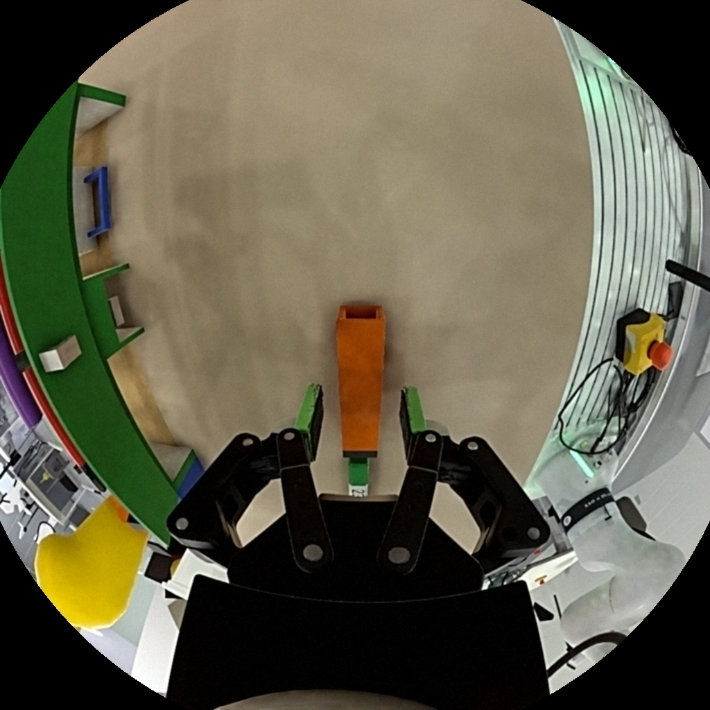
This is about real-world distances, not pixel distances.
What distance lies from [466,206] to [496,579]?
1766 millimetres

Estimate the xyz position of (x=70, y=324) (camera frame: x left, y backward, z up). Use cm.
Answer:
(15.3, -8.6, 1.7)

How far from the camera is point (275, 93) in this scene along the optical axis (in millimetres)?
93

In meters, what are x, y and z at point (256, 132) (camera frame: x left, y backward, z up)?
(0.054, -0.104, 0.120)

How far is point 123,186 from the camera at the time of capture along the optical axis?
110 mm

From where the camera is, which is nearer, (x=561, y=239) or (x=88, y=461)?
(x=88, y=461)

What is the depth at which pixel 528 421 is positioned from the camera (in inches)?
7.62

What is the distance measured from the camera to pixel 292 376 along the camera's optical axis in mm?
176

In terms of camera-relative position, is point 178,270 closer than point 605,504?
Yes

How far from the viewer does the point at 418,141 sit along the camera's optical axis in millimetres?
107

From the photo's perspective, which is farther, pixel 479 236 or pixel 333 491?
pixel 333 491

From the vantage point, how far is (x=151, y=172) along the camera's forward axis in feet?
0.357

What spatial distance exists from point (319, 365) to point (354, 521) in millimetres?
107

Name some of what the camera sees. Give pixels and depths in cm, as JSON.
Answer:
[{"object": "sheath", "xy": [358, 351], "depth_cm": 13.9}]

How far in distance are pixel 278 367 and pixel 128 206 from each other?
160mm

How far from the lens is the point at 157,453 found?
20.8 cm

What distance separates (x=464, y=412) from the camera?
0.188 m
